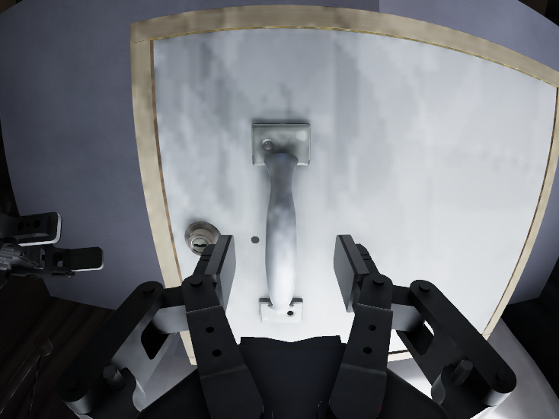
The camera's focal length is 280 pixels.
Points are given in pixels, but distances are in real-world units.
point (402,353) distance from point (335,98): 8.5 in
point (475,55) distance from point (525,116): 2.3 in
point (289,224) distance from point (78,299): 22.2 in
point (335,98)/point (78,299) farther from lens: point (78,299)
point (475,55) depth from viewpoint: 4.6 in
farther of point (402,353) and point (348,290): point (402,353)
point (289,224) z-depth: 5.2 in
point (525,116) camera distance: 5.1 in
